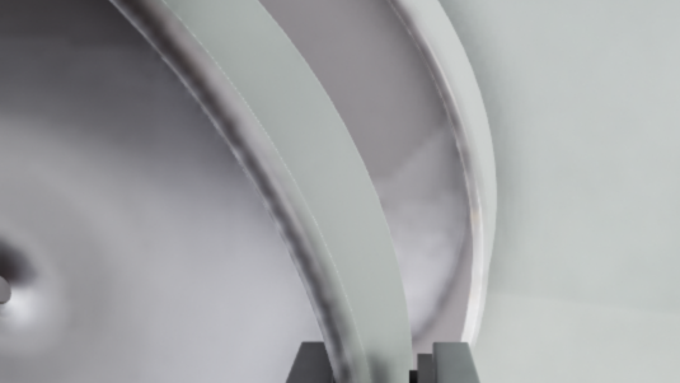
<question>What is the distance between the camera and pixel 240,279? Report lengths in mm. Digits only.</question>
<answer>147</answer>
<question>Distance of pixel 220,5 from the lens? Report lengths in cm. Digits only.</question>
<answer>11.2</answer>
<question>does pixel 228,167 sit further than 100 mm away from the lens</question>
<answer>Yes</answer>
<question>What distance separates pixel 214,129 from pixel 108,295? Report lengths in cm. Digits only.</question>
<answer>3.7</answer>
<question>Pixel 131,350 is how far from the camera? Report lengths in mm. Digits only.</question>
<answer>159</answer>
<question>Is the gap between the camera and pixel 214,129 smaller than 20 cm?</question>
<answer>Yes</answer>
